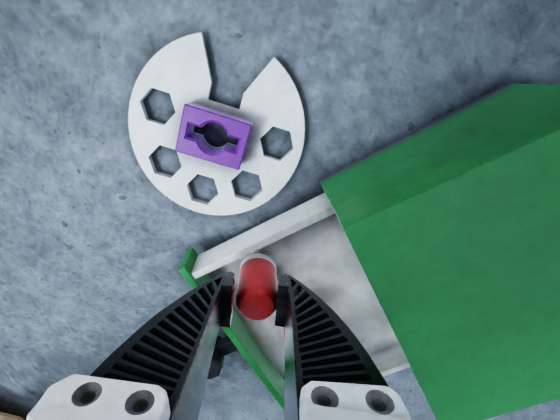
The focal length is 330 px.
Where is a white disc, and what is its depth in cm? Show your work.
Position in the image: (265, 94)
Edges: (130, 98), (300, 157)
Size in the image = sqrt((300 - 130)^2 + (157 - 98)^2) = 180 px
True size: about 6.4 cm
Distance = focal length * true size / size in the image = 330 * 6.4 / 180 = 11.7 cm
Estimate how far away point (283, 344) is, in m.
0.154
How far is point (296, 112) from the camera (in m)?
0.116
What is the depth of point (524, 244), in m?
0.087
